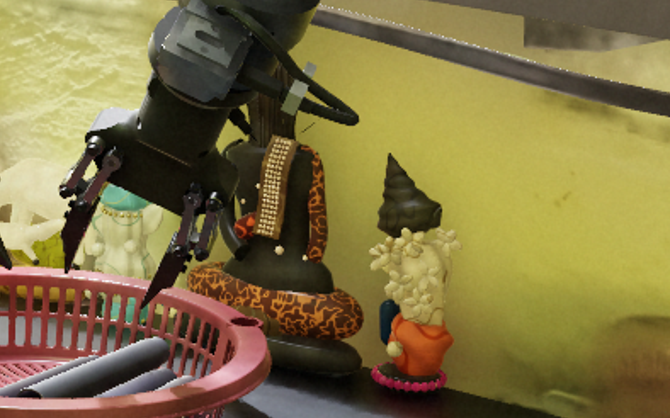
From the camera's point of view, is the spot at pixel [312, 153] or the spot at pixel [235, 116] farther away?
the spot at pixel [312, 153]
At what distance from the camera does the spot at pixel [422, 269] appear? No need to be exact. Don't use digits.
one hundred fifty centimetres
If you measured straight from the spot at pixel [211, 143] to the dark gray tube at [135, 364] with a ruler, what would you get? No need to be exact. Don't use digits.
twenty-six centimetres
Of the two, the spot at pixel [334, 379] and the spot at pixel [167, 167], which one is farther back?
the spot at pixel [334, 379]
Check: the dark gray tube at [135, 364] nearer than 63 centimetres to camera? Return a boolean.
false
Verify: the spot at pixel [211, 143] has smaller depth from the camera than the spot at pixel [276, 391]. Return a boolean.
true
